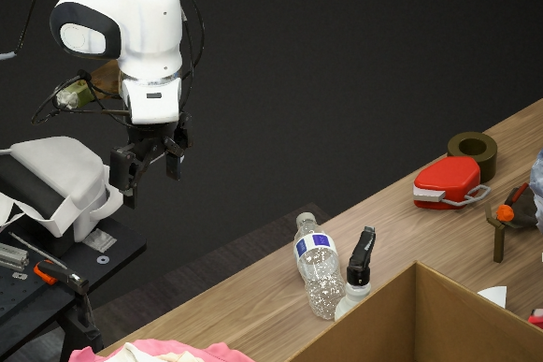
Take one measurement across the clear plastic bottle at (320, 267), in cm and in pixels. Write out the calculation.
Real size ≈ 6.1 cm
Edge pixels: (300, 273), (339, 262)
Size in pixels = sqrt((339 - 300)^2 + (273 - 262)^2) = 41 px
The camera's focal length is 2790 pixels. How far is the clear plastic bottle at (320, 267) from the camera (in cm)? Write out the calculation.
Distance from the camera = focal length * real size / size in pixels = 2790 * 6.1 / 41 = 415.1 cm
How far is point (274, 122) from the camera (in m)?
5.73
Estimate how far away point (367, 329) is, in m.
3.88
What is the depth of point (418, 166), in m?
5.60
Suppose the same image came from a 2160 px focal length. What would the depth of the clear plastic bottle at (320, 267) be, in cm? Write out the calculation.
Distance from the camera = focal length * real size / size in pixels = 2160 * 6.1 / 41 = 321.4 cm
